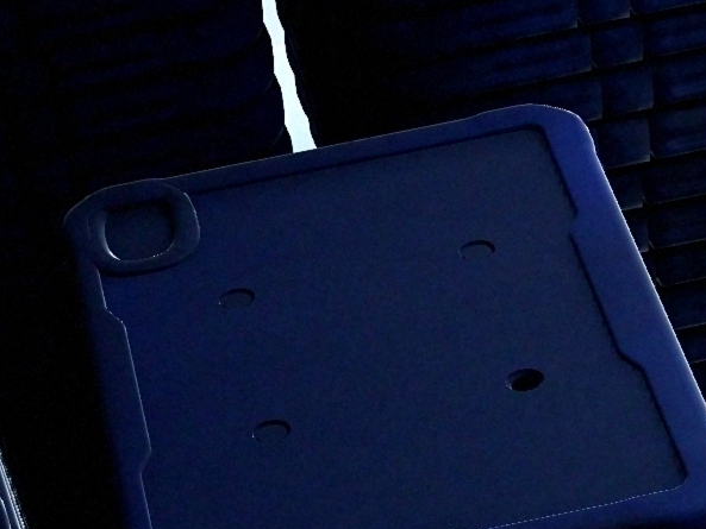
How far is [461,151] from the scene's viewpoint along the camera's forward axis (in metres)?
1.073

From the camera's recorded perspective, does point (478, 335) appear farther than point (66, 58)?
No

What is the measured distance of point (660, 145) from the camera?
3.698 ft

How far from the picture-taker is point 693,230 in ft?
3.782

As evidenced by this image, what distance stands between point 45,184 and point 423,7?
12.3 cm

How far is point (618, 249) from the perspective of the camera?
101.7 cm

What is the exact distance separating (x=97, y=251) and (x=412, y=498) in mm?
153

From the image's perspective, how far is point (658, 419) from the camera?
952 mm

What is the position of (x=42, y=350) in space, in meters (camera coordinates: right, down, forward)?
(-0.088, 0.024, 1.096)

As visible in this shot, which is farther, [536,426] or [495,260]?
[495,260]

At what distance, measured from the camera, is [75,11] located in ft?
3.554

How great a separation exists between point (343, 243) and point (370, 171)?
0.119ft

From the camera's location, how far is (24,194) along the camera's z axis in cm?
111.3

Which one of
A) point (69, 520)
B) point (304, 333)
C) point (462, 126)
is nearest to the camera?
point (304, 333)

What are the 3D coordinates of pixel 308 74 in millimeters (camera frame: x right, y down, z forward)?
(-14, -60, 1234)

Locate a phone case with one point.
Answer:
(407, 287)

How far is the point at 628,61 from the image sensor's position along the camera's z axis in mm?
1109

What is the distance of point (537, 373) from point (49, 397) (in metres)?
0.173
